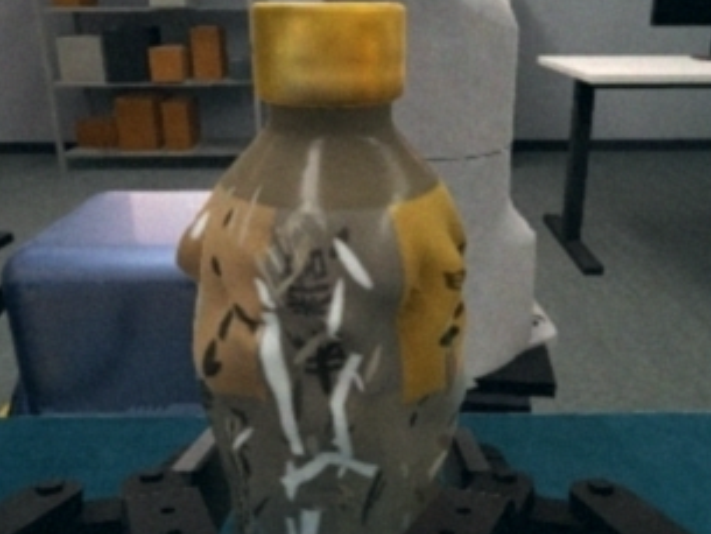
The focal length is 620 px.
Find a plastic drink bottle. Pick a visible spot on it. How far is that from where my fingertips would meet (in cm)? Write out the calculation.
Where the fingertips would meet: at (339, 465), depth ≈ 17.0 cm
Plastic drink bottle: at (313, 339), depth ≈ 11.3 cm
Ahead = object depth − fingertip depth = 11.3 − 17.0 = -5.7 cm
Right of the fingertips ≈ -0.1 cm
Down from the fingertips ≈ -4.8 cm
Straight-line distance = √(ahead² + right² + down²) = √((-5.7)² + (-0.1)² + (-4.8)²) = 7.5 cm
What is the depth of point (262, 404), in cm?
12.1
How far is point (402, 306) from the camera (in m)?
0.12
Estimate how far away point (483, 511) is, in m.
0.10
